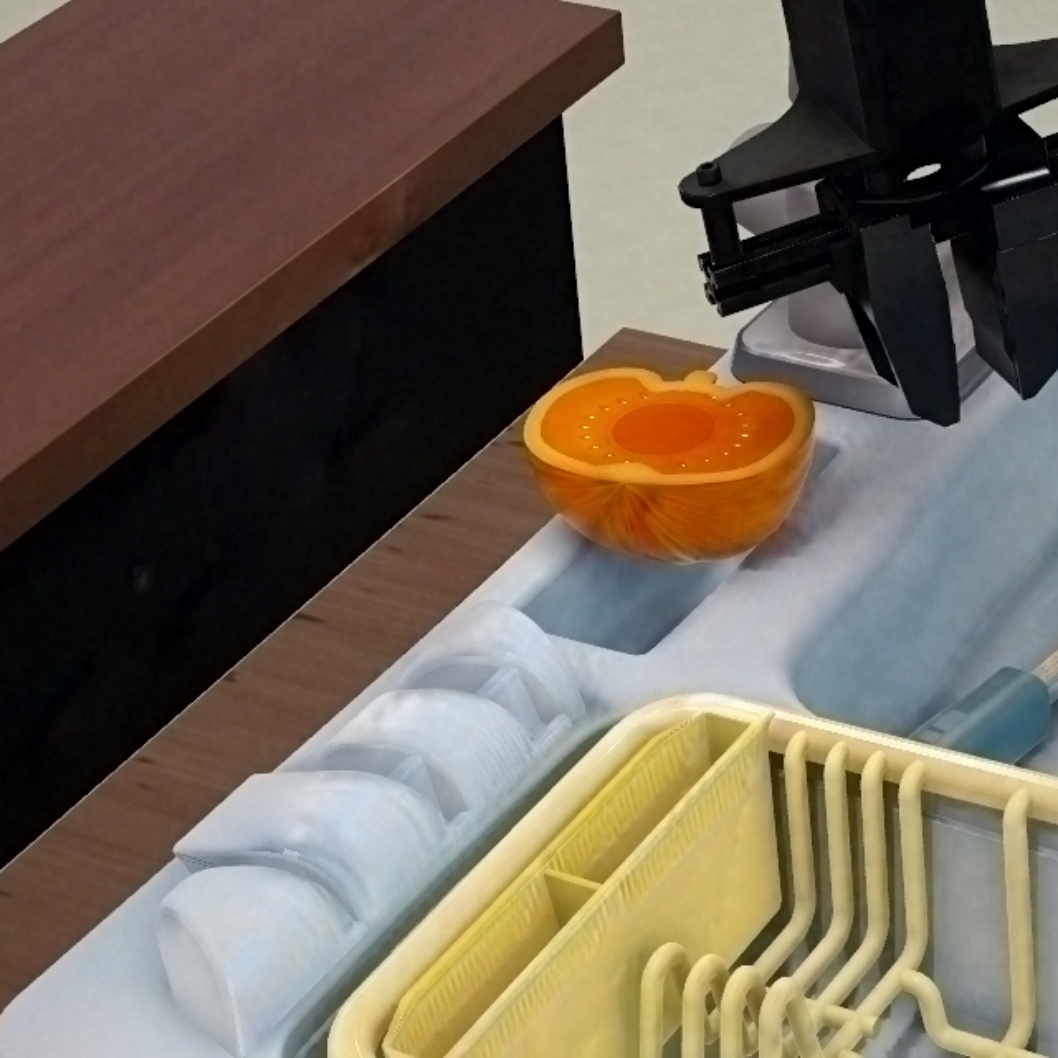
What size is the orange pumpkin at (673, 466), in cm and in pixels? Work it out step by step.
Real size: about 5.8 cm
Edges: (530, 462), (808, 470)
Size in pixels = sqrt((808 - 530)^2 + (470 - 462)^2) = 278 px
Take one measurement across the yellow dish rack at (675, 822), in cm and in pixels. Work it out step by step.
Real size: about 5.9 cm
Edges: (934, 745), (934, 1041)
Size in pixels = 1041 - 745 = 296 px
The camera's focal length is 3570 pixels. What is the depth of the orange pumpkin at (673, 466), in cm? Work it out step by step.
Distance = focal length * real size / size in pixels = 3570 * 5.8 / 278 = 74.5 cm
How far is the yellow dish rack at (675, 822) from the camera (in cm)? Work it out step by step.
Distance = focal length * real size / size in pixels = 3570 * 5.9 / 296 = 71.2 cm
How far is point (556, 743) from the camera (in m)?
0.707
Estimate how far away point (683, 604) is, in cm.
81.7
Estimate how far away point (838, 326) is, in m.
0.819
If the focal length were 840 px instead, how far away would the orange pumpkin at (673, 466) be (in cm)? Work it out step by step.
Distance = focal length * real size / size in pixels = 840 * 5.8 / 278 = 17.5 cm
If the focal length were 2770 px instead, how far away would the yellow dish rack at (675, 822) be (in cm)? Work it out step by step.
Distance = focal length * real size / size in pixels = 2770 * 5.9 / 296 = 55.2 cm
